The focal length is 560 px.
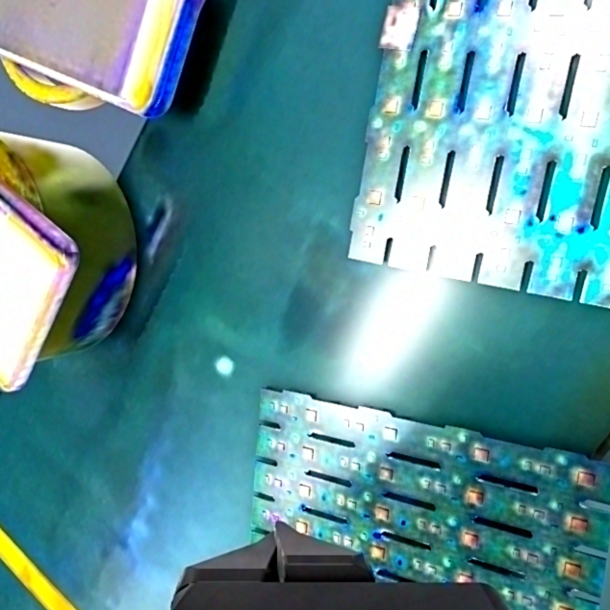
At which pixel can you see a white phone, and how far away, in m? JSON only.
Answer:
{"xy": [120, 19], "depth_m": 0.232}

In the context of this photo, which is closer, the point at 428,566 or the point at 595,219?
the point at 595,219

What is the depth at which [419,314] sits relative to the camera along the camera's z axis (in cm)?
21.9

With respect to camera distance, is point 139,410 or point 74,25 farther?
point 139,410

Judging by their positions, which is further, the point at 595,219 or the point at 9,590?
the point at 9,590

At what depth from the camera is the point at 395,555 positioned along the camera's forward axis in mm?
229

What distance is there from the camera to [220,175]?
249mm

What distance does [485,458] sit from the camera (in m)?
0.209

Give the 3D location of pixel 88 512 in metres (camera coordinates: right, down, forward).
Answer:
(-0.118, 0.112, 0.303)

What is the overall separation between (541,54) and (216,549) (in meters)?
0.248

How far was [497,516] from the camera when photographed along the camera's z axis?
0.211m

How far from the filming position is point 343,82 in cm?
22.2

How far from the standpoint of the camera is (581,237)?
19.0 centimetres

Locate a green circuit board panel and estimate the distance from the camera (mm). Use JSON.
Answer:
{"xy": [529, 598], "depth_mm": 209}

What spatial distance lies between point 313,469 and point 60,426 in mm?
153

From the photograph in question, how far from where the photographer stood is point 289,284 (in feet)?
0.789

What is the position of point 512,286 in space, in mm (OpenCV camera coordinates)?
(73, -7, 201)

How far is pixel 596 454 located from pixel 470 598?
0.161m

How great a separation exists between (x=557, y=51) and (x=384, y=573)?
207 millimetres
